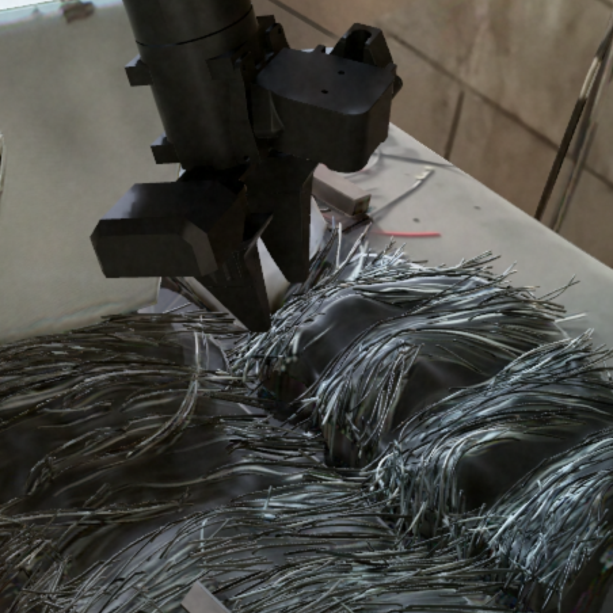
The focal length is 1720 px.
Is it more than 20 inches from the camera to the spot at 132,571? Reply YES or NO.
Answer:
YES
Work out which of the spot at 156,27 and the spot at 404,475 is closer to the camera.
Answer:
the spot at 156,27
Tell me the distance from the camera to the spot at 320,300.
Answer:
45.0 inches
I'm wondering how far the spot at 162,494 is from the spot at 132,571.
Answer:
3.3 inches
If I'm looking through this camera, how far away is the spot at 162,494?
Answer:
38.5 inches
